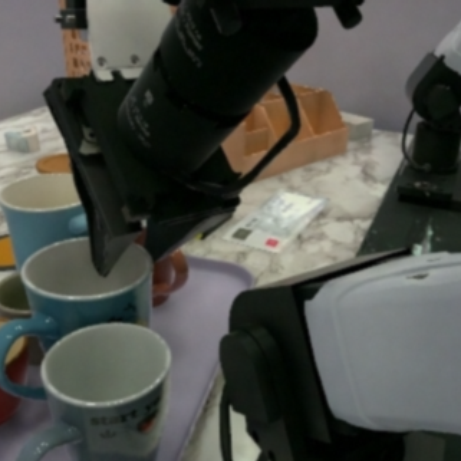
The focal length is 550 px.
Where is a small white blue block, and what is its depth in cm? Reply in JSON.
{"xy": [20, 140], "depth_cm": 84.8}
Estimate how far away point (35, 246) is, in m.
0.445
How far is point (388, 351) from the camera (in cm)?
18.0
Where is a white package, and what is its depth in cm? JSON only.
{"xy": [264, 220], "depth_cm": 65.7}
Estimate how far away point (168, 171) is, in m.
0.298
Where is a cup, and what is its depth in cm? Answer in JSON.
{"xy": [94, 397], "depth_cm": 33.7}
